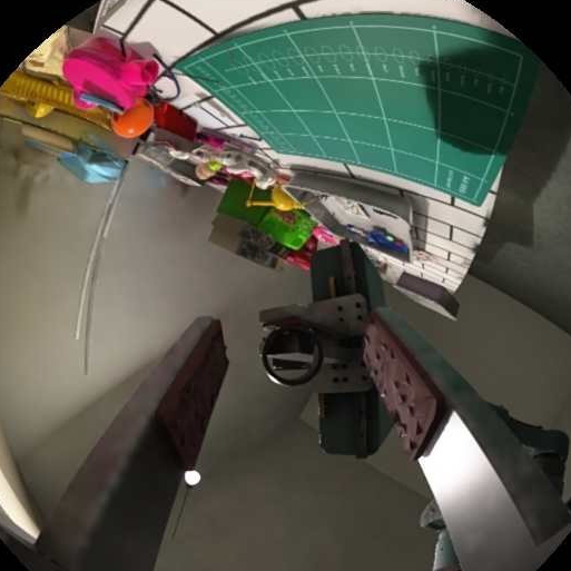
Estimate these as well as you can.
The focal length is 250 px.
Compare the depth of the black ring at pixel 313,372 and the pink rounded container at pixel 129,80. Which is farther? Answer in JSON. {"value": "pink rounded container"}
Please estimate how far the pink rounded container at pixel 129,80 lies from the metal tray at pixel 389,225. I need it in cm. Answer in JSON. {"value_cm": 50.6}
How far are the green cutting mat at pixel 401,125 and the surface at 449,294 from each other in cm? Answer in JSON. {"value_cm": 84.5}
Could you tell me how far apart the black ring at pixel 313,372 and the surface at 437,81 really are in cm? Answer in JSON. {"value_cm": 19.5}
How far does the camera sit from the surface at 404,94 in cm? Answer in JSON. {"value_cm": 13.7}
